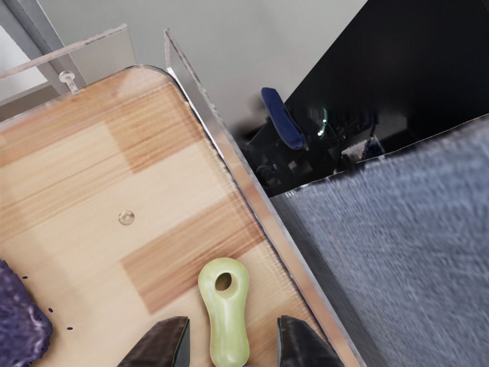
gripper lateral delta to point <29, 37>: left by 21.9 cm
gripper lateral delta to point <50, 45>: left by 21.1 cm
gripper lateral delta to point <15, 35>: left by 22.3 cm
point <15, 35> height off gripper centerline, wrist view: up by 20.4 cm
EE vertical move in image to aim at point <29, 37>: up
